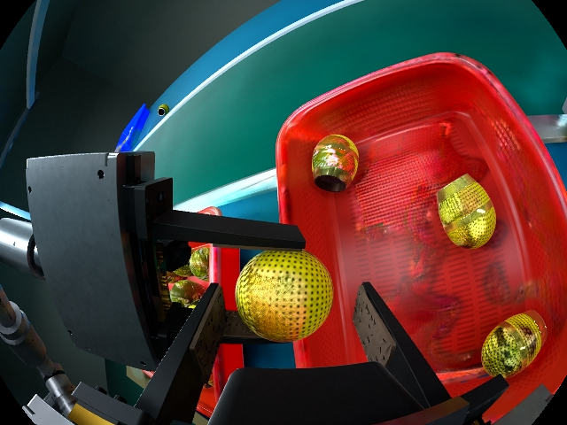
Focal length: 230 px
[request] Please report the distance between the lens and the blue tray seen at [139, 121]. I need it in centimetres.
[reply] about 116.4 centimetres
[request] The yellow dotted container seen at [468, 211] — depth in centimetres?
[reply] about 13.8 centimetres
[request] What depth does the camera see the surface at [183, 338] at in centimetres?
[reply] about 6.8 centimetres
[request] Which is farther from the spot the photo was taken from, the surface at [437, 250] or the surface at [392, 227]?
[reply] the surface at [392, 227]
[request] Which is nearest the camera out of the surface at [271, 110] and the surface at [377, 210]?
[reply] the surface at [377, 210]
